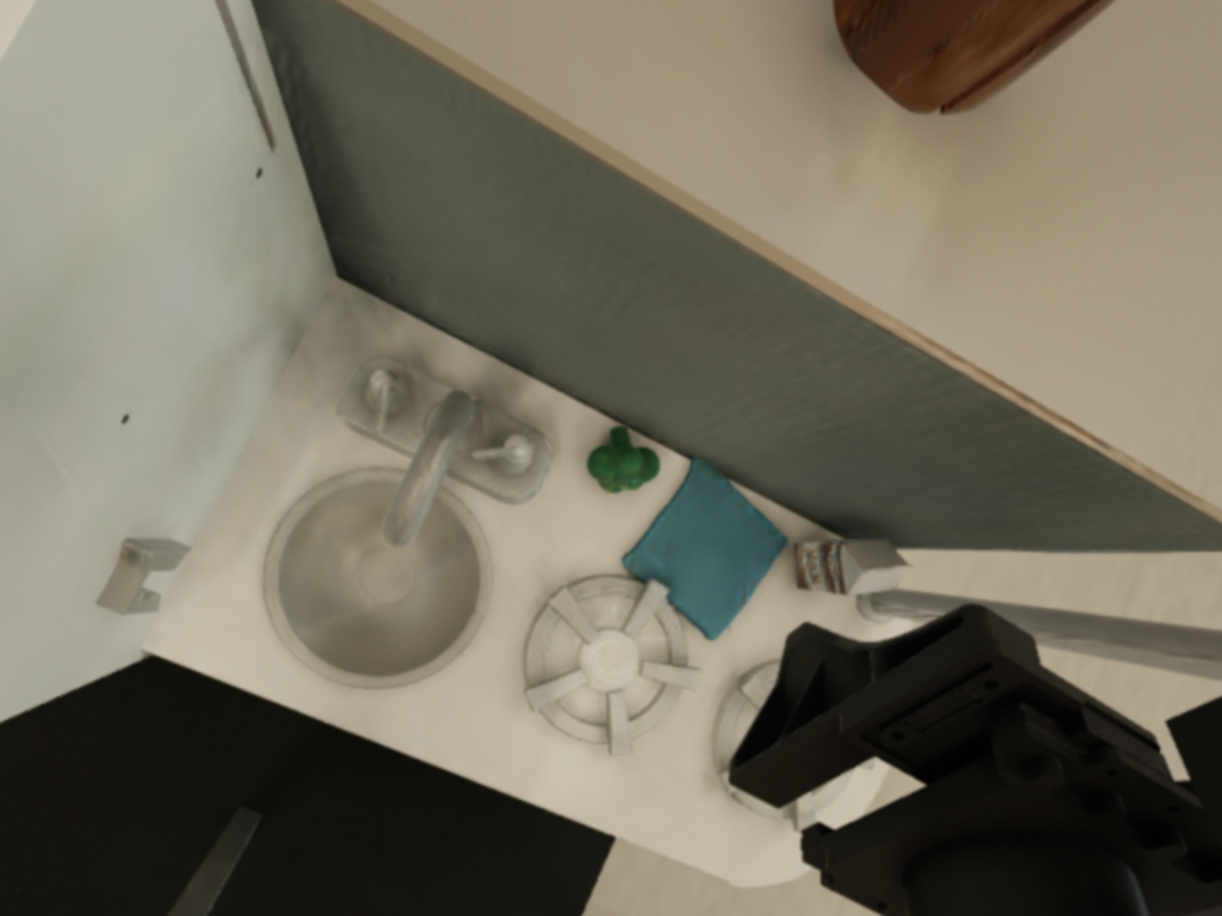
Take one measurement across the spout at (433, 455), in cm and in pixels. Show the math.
Real size ≈ 9.6 cm
Opposite edges: (391, 546), (464, 390)
Size in the image = √((464 − 391)² + (546 − 390)²) = 172 px
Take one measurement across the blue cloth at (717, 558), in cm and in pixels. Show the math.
Real size ≈ 10.1 cm
Opposite edges: (661, 510), (754, 590)
Size in the image = √((754 − 661)² + (590 − 510)²) = 123 px
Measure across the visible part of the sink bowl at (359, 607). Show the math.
Real size ≈ 15.9 cm
Opposite edges: (297, 659), (457, 498)
Size in the image = √((457 − 297)² + (659 − 498)²) = 227 px
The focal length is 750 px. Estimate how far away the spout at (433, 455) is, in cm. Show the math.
Distance from the camera = focal length × real size ÷ size in the image = 750 × 9.6 ÷ 172 = 41.9 cm
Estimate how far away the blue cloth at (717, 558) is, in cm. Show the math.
Distance from the camera = focal length × real size ÷ size in the image = 750 × 10.1 ÷ 123 = 61.6 cm
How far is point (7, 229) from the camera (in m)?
0.202
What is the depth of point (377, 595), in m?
0.597
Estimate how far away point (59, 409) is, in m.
0.269
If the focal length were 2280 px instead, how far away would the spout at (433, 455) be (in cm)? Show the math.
Distance from the camera = focal length × real size ÷ size in the image = 2280 × 9.6 ÷ 172 = 127.3 cm
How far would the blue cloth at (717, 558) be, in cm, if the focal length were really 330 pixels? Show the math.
Distance from the camera = focal length × real size ÷ size in the image = 330 × 10.1 ÷ 123 = 27.1 cm
